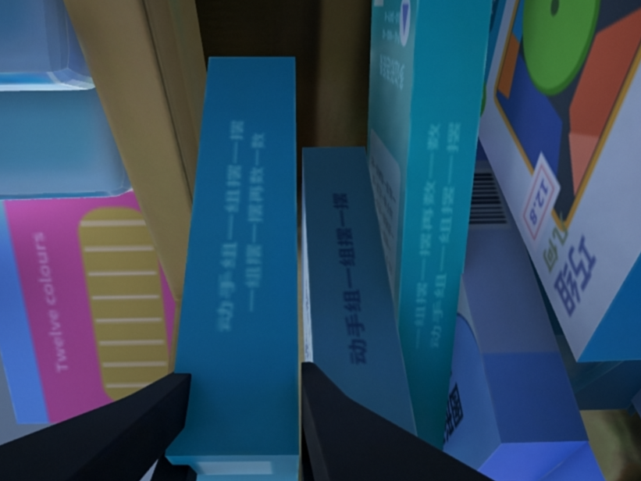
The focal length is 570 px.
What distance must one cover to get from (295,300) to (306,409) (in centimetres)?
3.2

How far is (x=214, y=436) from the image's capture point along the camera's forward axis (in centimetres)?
11.2

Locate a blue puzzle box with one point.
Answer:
(251,144)

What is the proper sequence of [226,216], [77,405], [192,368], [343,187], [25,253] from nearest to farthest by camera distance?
1. [192,368]
2. [226,216]
3. [343,187]
4. [25,253]
5. [77,405]

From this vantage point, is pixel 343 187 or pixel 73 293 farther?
pixel 73 293

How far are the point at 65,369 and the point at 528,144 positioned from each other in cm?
41.3

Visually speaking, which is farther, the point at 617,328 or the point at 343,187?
the point at 343,187

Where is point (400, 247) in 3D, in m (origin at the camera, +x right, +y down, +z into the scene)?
(0.024, 0.002, 0.172)

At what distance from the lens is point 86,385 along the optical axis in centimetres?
45.9

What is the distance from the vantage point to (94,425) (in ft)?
0.270

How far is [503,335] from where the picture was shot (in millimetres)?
161

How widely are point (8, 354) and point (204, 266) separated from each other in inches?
15.42

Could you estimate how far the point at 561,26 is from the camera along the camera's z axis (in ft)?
0.460

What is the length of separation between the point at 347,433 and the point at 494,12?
15.3 cm

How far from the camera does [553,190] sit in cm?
14.8

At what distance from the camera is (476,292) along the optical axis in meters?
0.169

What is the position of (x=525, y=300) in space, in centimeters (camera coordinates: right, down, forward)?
(5.9, 1.7, 16.8)

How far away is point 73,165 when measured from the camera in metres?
0.231
